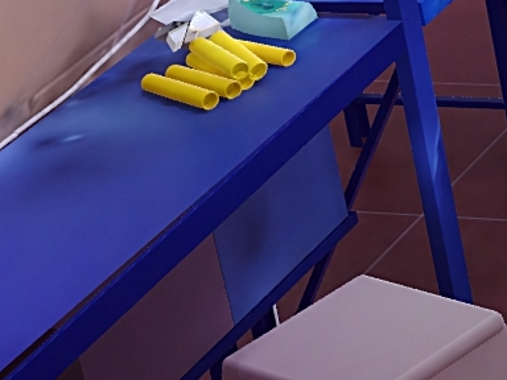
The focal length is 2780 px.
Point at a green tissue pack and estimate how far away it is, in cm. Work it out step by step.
Location: (243, 13)
Endpoints: (228, 11), (310, 23)
Apparent span = √((310 − 228)² + (23 − 11)²) = 83 px
Real span ≈ 12.5 cm
Depth = focal length × real span / apparent span = 2780 × 12.5 / 83 = 418.7 cm
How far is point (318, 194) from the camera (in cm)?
419.9
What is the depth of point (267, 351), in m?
3.753
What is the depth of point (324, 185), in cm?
421.2
